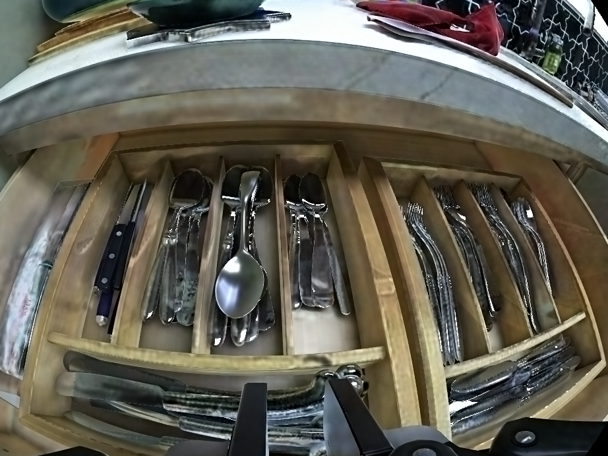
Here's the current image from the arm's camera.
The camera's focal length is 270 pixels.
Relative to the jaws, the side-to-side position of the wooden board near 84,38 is 9.1 inches to the left.
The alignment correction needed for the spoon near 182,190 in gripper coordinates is 4.4 inches to the left and 5.0 inches up.
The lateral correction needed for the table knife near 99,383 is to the left.
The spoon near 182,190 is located 10.9 inches from the end effector's fingertips.
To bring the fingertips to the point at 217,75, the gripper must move 1.7 inches to the left, 6.4 inches up and 2.6 inches forward.
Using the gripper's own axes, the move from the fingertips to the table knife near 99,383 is 5.5 inches to the left, 2.2 inches down and 3.6 inches forward.
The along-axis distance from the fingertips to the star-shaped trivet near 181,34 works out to 1.7 inches.
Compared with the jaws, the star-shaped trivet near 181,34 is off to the left.
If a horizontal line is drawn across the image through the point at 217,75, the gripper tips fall below it.
